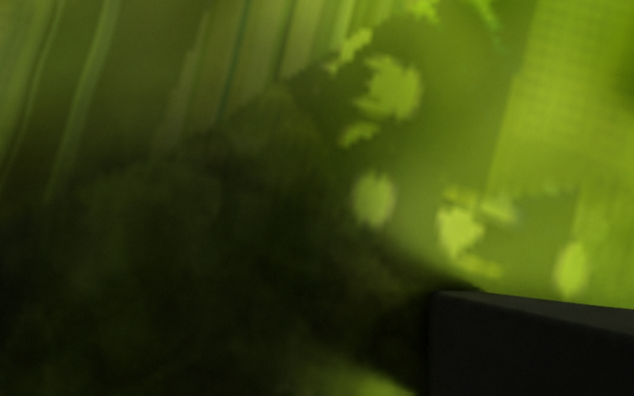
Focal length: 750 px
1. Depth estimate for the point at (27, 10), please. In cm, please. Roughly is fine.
7 centimetres
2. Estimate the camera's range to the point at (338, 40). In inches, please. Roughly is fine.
3 inches
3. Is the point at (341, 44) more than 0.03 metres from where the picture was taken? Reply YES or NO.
YES
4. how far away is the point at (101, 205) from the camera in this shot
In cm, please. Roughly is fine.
7 centimetres
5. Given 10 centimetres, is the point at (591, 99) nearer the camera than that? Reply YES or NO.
YES
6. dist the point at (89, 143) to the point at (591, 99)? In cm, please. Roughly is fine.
4 centimetres
